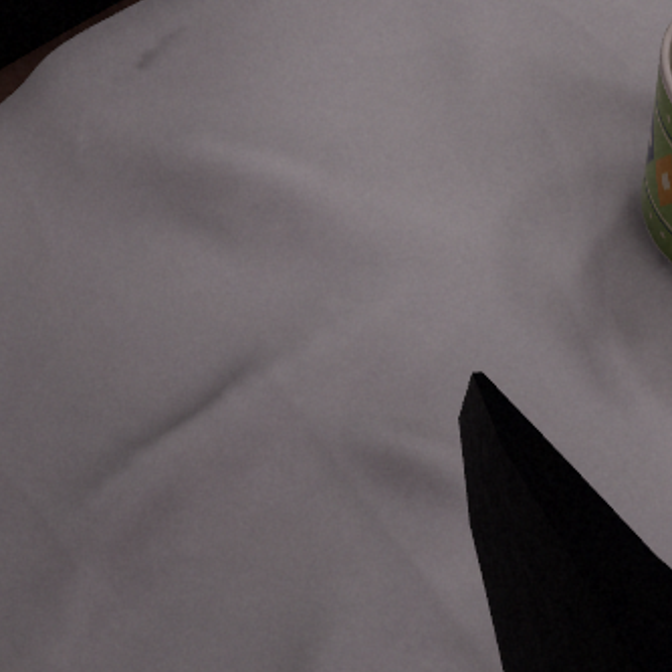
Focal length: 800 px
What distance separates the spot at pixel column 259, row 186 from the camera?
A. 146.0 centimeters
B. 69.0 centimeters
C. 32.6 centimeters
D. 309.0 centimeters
C
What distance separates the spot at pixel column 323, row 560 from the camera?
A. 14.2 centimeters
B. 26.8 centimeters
B
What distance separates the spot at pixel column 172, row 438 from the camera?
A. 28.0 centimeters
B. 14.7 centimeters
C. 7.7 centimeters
A
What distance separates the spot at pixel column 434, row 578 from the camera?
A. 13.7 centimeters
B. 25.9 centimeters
B
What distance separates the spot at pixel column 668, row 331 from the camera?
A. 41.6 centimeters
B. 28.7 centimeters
B
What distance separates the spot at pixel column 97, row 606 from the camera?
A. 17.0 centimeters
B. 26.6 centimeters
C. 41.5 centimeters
B
